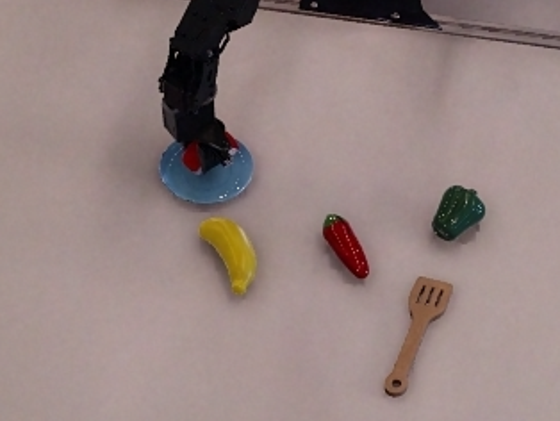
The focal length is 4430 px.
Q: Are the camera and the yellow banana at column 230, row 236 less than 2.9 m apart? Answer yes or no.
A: No
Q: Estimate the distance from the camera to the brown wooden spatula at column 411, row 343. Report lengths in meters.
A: 4.28
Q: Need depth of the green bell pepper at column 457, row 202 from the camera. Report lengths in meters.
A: 4.35
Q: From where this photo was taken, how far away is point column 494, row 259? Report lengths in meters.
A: 4.36
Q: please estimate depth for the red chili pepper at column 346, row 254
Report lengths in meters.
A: 4.33
